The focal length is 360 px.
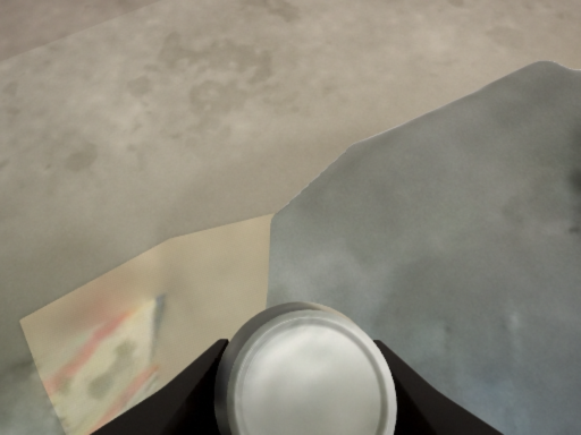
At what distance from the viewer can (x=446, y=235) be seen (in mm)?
184

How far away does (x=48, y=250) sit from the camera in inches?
18.13

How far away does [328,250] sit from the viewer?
213 mm

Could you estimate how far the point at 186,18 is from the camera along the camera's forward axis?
2.048ft

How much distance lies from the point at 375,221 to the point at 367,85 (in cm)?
41.3

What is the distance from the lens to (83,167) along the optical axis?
509mm

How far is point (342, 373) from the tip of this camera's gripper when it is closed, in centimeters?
6.0

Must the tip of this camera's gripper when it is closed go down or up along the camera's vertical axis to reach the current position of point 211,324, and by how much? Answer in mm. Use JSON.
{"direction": "down", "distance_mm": 80}

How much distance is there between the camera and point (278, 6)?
2.067 ft

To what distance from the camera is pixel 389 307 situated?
194 millimetres

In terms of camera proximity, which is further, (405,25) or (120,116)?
(405,25)

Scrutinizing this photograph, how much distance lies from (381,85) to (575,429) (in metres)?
0.49

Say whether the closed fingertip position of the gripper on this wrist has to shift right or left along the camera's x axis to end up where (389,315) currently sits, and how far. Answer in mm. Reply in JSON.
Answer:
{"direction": "right", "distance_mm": 50}

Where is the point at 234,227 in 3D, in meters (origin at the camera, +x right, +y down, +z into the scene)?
(-0.072, 0.012, 0.463)

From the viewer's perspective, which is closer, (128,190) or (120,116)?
(128,190)

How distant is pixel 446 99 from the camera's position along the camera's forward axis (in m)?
0.54

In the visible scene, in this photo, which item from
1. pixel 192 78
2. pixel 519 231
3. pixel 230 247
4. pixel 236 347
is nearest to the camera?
pixel 236 347

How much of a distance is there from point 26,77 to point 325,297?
2.099ft

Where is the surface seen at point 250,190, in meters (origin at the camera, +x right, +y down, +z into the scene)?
(-0.054, -0.036, 0.486)

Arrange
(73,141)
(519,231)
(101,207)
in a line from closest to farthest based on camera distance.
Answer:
(519,231) < (101,207) < (73,141)

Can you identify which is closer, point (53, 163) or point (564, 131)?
point (564, 131)

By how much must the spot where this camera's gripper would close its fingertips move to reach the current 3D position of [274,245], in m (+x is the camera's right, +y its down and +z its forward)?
(-0.013, -0.026, 0.111)

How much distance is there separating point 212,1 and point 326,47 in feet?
0.75

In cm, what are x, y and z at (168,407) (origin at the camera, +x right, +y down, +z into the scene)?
(-2.4, 3.7, 7.0)

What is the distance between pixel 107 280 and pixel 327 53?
465mm

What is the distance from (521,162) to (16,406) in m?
0.52

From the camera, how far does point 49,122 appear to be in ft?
1.78
